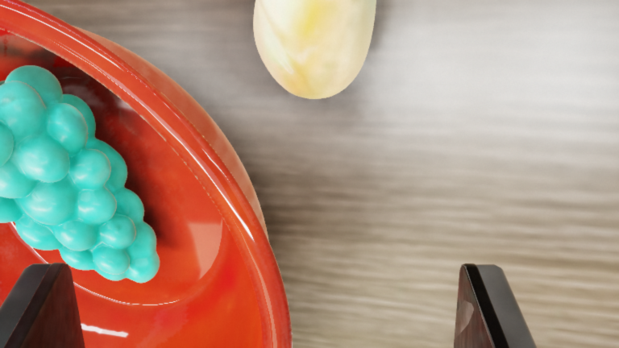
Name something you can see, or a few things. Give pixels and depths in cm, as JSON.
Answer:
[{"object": "teal grapes", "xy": [98, 232], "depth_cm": 19.4}]

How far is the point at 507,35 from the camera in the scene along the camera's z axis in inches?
6.26

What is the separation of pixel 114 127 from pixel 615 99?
140 millimetres

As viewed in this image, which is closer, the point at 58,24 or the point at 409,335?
the point at 58,24

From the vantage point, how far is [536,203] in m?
0.18

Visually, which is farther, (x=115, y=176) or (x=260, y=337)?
(x=115, y=176)

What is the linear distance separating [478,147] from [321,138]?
43mm

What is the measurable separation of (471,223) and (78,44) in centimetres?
11.3

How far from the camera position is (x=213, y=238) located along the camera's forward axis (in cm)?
21.0

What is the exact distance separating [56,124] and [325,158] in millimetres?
74

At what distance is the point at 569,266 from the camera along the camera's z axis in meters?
0.18

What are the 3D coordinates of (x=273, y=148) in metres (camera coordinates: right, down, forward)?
(-0.011, -0.007, 0.193)

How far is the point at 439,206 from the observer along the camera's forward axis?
0.19m

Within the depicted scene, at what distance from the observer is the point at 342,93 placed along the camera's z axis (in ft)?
0.59

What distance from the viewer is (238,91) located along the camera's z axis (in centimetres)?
18.8

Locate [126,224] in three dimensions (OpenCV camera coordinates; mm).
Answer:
(-54, 15, 196)

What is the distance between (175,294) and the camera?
227mm

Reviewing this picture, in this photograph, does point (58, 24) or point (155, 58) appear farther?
point (155, 58)
